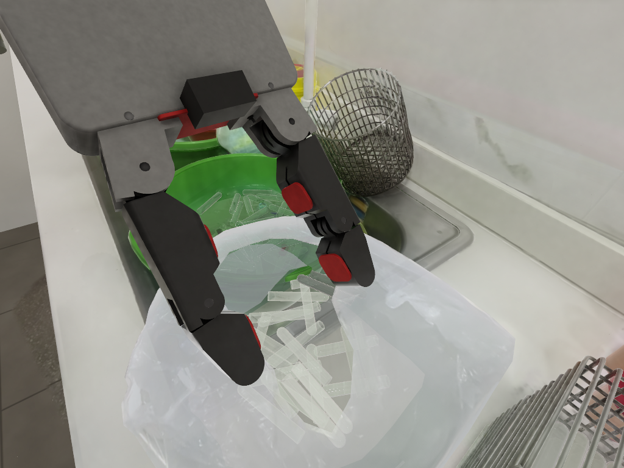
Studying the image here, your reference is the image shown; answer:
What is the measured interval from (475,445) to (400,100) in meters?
0.42

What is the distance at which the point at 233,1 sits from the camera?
24.0 cm

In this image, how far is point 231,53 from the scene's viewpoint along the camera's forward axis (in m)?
0.23

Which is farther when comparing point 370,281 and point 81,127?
point 370,281

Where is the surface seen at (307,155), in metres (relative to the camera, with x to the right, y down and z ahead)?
(-0.004, -0.066, 0.262)

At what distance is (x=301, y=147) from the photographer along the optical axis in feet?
0.85

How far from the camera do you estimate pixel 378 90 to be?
1.751 feet

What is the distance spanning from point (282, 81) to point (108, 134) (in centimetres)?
13.8

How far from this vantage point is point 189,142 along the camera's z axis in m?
0.63

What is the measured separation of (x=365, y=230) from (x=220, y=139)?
0.34 meters

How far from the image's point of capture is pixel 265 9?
0.837ft

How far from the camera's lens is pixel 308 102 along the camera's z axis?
2.103ft

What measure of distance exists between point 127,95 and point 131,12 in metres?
0.06

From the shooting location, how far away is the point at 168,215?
0.20 metres

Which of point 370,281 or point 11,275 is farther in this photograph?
point 11,275

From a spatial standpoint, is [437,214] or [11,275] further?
[11,275]

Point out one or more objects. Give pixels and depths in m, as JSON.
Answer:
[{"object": "clear test tube", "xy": [328, 400], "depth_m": 0.278}, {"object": "metal wire rack", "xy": [552, 392], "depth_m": 0.209}, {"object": "cylindrical wire basket", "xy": [403, 108], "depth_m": 0.464}, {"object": "white tap", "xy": [312, 24], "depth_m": 0.550}]

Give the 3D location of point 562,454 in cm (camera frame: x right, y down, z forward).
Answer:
(12.2, 10.8, 15.0)
